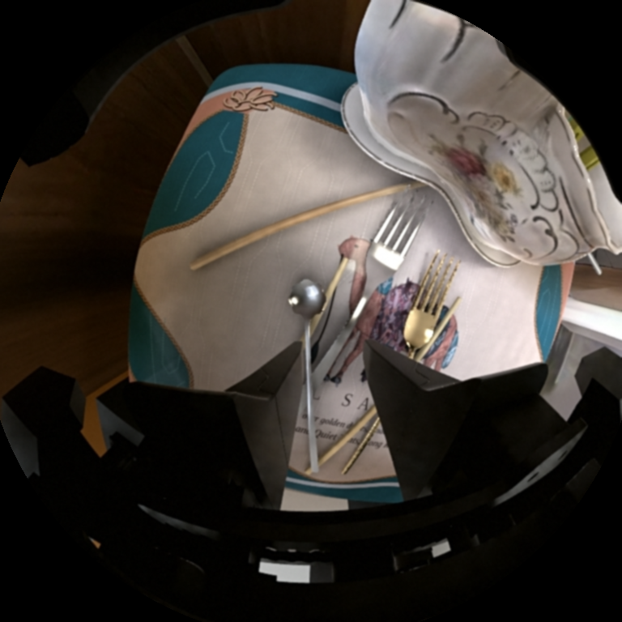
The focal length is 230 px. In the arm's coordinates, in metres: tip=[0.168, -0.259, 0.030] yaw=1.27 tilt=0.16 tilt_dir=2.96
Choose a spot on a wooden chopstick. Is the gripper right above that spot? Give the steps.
Wooden chopstick: at (328, 291)
Spot straight below the gripper: (328, 323)
Offset right in the image ≈ 0.000 m
Offset up in the image ≈ 0.024 m
Image right, in the arm's axes = (cos(yaw), sin(yaw)) = (cos(1.27), sin(1.27)) = (0.296, 0.955)
Image up, in the arm's axes = (-sin(yaw), cos(yaw)) = (-0.955, 0.296)
Move = offset right * image right + offset up * image up = 0.000 * (0.296, 0.955) + 0.024 * (-0.955, 0.296) = (-0.023, 0.007) m
Target = tip + move = (0.168, -0.259) + (-0.023, 0.007) = (0.145, -0.252) m
Length of the move = sqrt((-0.023)^2 + 0.007^2) = 0.024 m
Lined up (within 0.02 m)? 0.024 >= 0.02, so no
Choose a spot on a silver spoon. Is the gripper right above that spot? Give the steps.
Silver spoon: at (308, 296)
Spot straight below the gripper: (328, 323)
Offset right in the image ≈ -0.014 m
Offset up in the image ≈ 0.020 m
Image right, in the arm's axes = (cos(yaw), sin(yaw)) = (cos(1.27), sin(1.27)) = (0.296, 0.955)
Image up, in the arm's axes = (-sin(yaw), cos(yaw)) = (-0.955, 0.296)
Move = offset right * image right + offset up * image up = -0.014 * (0.296, 0.955) + 0.020 * (-0.955, 0.296) = (-0.023, -0.007) m
Target = tip + move = (0.168, -0.259) + (-0.023, -0.007) = (0.145, -0.266) m
Length of the move = sqrt((-0.023)^2 + (-0.007)^2) = 0.024 m
Lined up (within 0.02 m)? 0.024 >= 0.02, so no
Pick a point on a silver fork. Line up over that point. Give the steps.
Silver fork: at (386, 256)
Spot straight below the gripper: (328, 323)
Offset right in the image ≈ 0.042 m
Offset up in the image ≈ 0.048 m
Image right, in the arm's axes = (cos(yaw), sin(yaw)) = (cos(1.27), sin(1.27)) = (0.296, 0.955)
Image up, in the arm's axes = (-sin(yaw), cos(yaw)) = (-0.955, 0.296)
Move = offset right * image right + offset up * image up = 0.042 * (0.296, 0.955) + 0.048 * (-0.955, 0.296) = (-0.033, 0.054) m
Target = tip + move = (0.168, -0.259) + (-0.033, 0.054) = (0.135, -0.205) m
Length of the move = sqrt((-0.033)^2 + 0.054^2) = 0.063 m
Lined up before moving (within 0.02 m)? 0.063 >= 0.02, so no
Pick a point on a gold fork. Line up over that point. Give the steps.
Gold fork: at (417, 324)
Spot straight below the gripper: (328, 323)
Offset right in the image ≈ 0.068 m
Offset up in the image ≈ -0.002 m
Image right, in the arm's axes = (cos(yaw), sin(yaw)) = (cos(1.27), sin(1.27)) = (0.296, 0.955)
Image up, in the arm's axes = (-sin(yaw), cos(yaw)) = (-0.955, 0.296)
Move = offset right * image right + offset up * image up = 0.068 * (0.296, 0.955) + (-0.002) * (-0.955, 0.296) = (0.022, 0.064) m
Target = tip + move = (0.168, -0.259) + (0.022, 0.064) = (0.190, -0.195) m
Length of the move = sqrt(0.022^2 + 0.064^2) = 0.068 m
Lined up before moving (within 0.02 m)? 0.068 >= 0.02, so no
